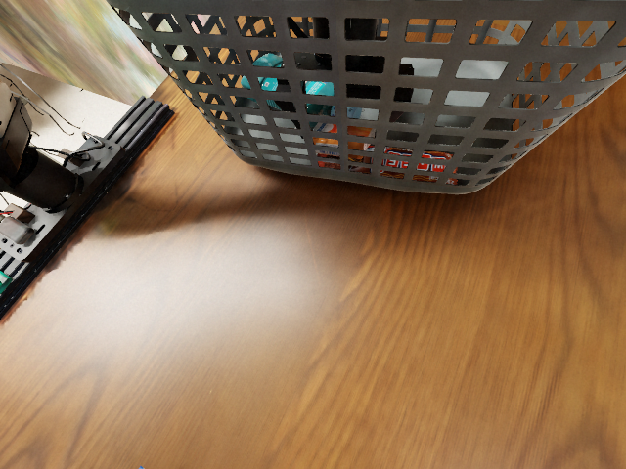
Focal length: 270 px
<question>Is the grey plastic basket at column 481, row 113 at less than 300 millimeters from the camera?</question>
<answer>Yes</answer>
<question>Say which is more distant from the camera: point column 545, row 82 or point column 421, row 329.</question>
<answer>point column 421, row 329</answer>
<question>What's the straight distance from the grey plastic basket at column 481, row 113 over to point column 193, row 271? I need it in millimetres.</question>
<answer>344</answer>
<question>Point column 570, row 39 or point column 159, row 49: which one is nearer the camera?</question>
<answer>point column 159, row 49</answer>
